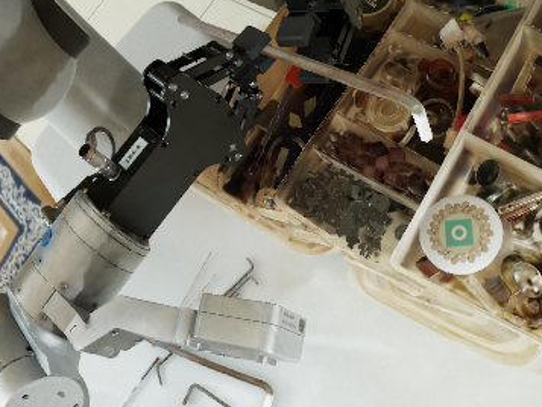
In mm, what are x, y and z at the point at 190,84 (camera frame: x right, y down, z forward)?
(-46, -65, 288)

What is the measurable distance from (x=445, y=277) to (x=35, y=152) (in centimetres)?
94.6

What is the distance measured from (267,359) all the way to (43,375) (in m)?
0.137

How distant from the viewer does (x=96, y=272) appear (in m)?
0.290

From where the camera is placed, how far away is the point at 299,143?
0.560 meters

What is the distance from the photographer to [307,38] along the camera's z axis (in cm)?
28.9

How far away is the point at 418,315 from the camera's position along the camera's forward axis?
0.443m

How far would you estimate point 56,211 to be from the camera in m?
0.341

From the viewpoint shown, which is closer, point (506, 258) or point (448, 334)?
point (506, 258)

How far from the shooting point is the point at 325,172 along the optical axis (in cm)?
47.3

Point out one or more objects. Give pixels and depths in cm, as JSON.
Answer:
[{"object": "large hex key", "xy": [301, 63], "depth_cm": 30.1}]

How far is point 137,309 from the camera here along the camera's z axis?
26.6 cm

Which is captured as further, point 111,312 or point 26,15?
point 26,15

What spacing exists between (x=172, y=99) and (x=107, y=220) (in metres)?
0.077

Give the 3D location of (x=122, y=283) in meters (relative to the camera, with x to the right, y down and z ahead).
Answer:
(-0.089, 0.049, 0.308)

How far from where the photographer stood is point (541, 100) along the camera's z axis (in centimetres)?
37.1

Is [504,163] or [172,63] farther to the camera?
[504,163]

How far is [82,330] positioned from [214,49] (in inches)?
6.99
